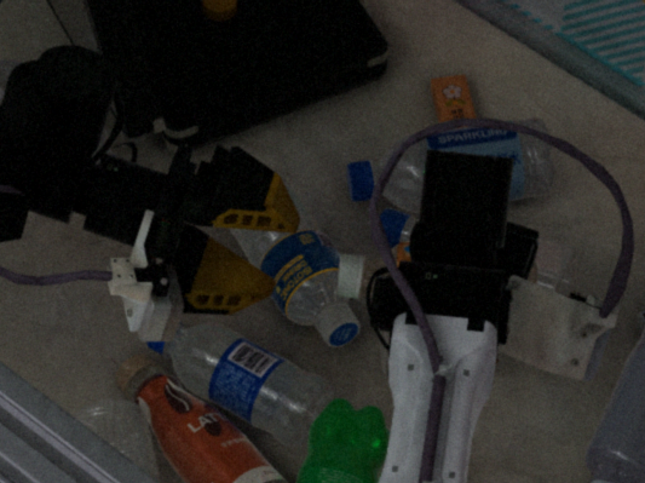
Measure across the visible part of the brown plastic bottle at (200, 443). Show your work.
Real span ≈ 5.5 cm
Endpoints: (175, 469), (227, 418)
Span in pixels = √((227 - 175)² + (469 - 418)²) = 73 px
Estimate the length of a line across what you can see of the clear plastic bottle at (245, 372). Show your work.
Real span ≈ 5.6 cm
Endpoints: (225, 408), (260, 346)
Span in pixels = √((260 - 225)² + (408 - 346)²) = 71 px
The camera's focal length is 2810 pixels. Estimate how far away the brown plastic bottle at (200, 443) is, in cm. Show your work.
Depth = focal length × real span / span in pixels = 2810 × 5.5 / 73 = 211.7 cm
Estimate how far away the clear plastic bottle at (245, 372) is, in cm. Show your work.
Depth = focal length × real span / span in pixels = 2810 × 5.6 / 71 = 221.6 cm
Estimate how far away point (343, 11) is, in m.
2.432
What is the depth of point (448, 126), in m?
1.766
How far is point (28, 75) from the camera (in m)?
1.922
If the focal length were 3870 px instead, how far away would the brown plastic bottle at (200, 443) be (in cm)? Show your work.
Depth = focal length × real span / span in pixels = 3870 × 5.5 / 73 = 291.6 cm
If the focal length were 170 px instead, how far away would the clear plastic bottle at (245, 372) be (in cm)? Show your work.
Depth = focal length × real span / span in pixels = 170 × 5.6 / 71 = 13.4 cm
